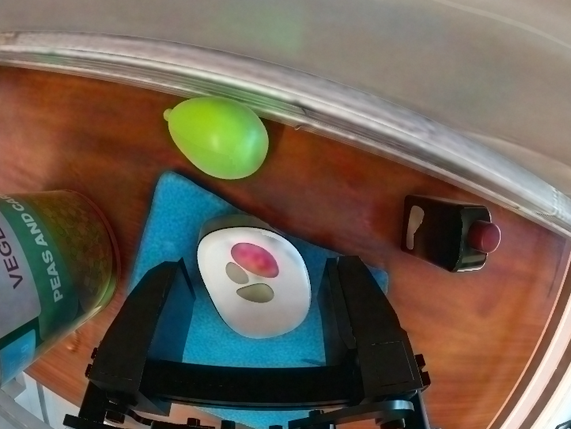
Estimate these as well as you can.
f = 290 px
* **the lime-green toy at x=223, y=141 depth estimate:** 8.7 centimeters
* **the spot at pixel x=69, y=130 depth estimate:** 11.8 centimeters
* **the spot at pixel x=344, y=220 depth estimate:** 12.1 centimeters
